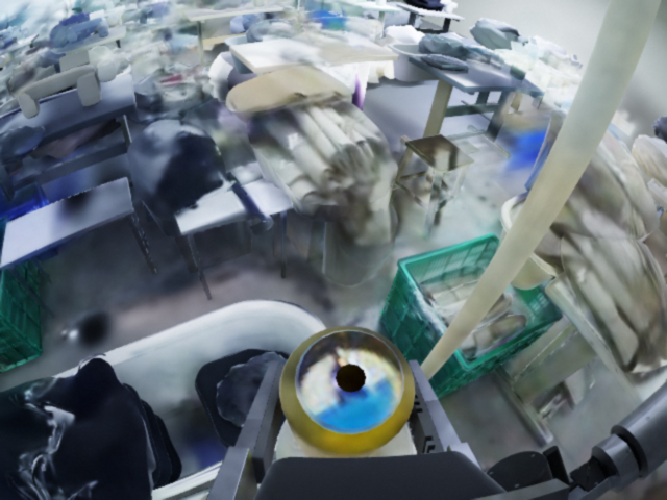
Tell me the distance from the viewpoint to the wooden stool near 437,159.
70.0 in
Tell me which of the grey-beige cloth near 617,306 and point 490,333 sits nearer to the lens.
the grey-beige cloth near 617,306
I'd like the distance from the camera to the thread stand near 634,28.
2.2 in
Distance of the yellow-rimmed spool near 353,404 from the lens?
3.7 in
What's the range from the camera to the white bench near 210,214?
51.3 in
Give the depth of point 437,320 relative to the camera.
46.7 in
Is the distance from the camera to point 19,277 smaller than the distance from the camera to point 625,344? True or false?
false
